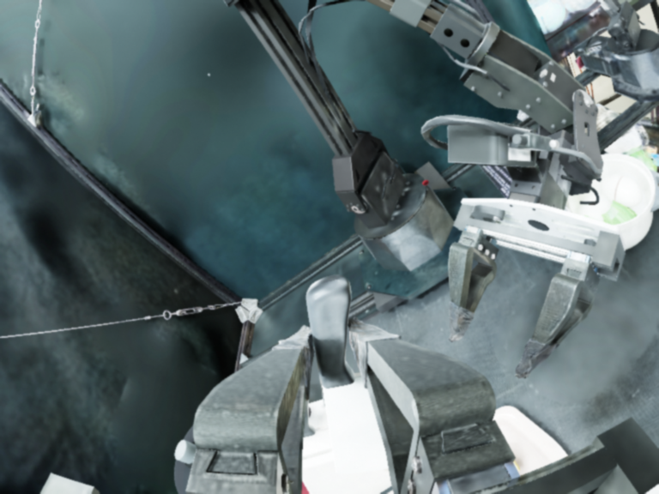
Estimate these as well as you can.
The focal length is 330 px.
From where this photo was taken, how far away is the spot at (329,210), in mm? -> 683 millimetres
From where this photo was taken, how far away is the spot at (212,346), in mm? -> 626 millimetres
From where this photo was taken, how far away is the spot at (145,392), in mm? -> 445 millimetres
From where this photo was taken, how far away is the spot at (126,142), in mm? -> 516 millimetres
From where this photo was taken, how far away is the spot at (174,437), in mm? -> 435 millimetres
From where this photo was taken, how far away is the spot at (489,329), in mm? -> 345 millimetres
